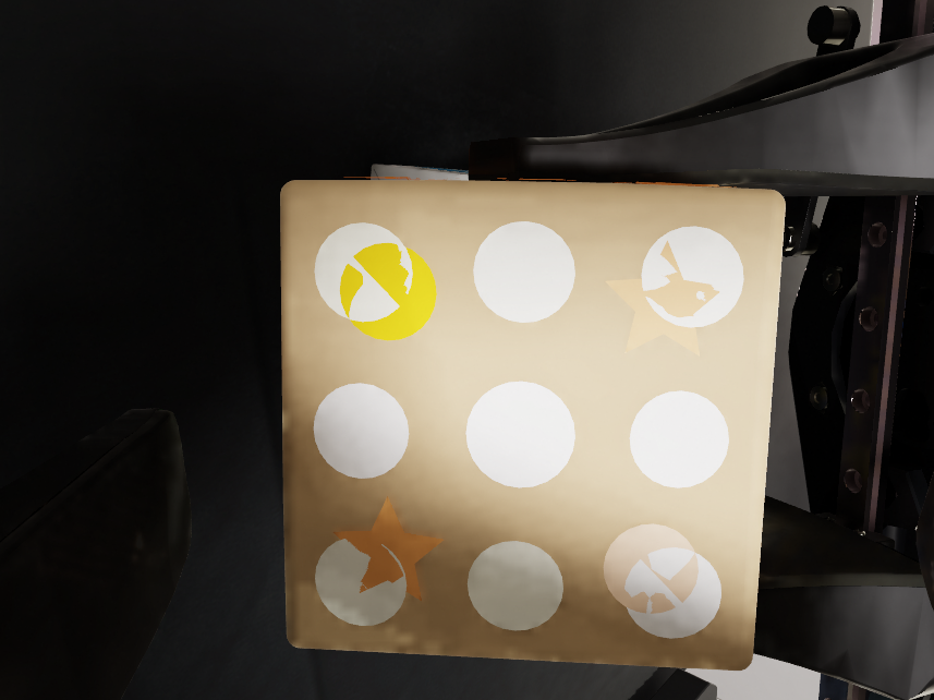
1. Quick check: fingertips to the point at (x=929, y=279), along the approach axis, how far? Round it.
5 cm
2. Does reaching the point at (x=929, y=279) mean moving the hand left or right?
right
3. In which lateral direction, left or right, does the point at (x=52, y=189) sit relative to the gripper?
left
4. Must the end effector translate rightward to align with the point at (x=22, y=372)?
no
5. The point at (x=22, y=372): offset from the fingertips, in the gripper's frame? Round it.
15 cm to the left, then 5 cm down, then 12 cm forward
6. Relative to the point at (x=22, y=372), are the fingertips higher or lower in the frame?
lower
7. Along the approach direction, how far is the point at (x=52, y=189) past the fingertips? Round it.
14 cm
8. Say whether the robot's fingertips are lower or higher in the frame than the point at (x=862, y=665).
higher
